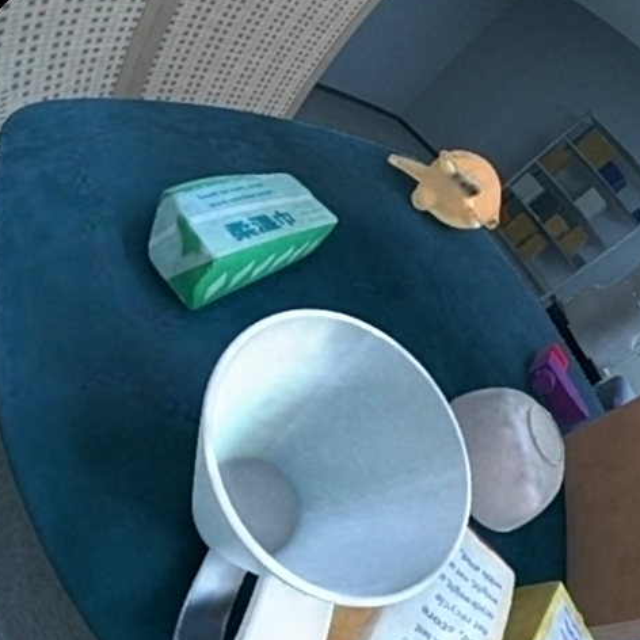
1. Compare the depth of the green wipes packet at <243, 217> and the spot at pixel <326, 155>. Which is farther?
The spot at pixel <326, 155>
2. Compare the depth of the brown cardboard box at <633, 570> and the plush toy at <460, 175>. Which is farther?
The plush toy
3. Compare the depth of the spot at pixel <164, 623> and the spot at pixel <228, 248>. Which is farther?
The spot at pixel <228, 248>
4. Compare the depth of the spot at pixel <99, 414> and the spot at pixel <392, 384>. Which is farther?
The spot at pixel <99, 414>
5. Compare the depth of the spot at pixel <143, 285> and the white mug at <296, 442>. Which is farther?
The spot at pixel <143, 285>
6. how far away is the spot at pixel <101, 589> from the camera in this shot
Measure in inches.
About 3.7 in
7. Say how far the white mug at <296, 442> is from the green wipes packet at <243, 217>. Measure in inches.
About 4.8 in
